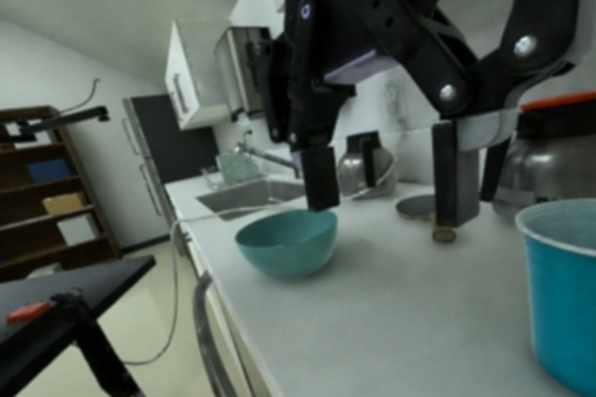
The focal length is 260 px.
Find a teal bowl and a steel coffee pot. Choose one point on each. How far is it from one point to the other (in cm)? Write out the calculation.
Teal bowl: pixel (287, 254), depth ≈ 34.9 cm
Steel coffee pot: pixel (367, 162), depth ≈ 62.7 cm
Gap in the image plane ≈ 25.4 cm
Depth gap = 62.7 − 34.9 = 27.8 cm
Straight-line distance = √(gap in the image plane² + depth gap²) = √(25.4² + 27.8²) = 37.7 cm
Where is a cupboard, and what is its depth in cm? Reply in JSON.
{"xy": [191, 83], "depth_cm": 151.5}
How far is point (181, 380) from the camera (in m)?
1.32
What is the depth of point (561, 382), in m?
0.18
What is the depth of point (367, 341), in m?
0.25
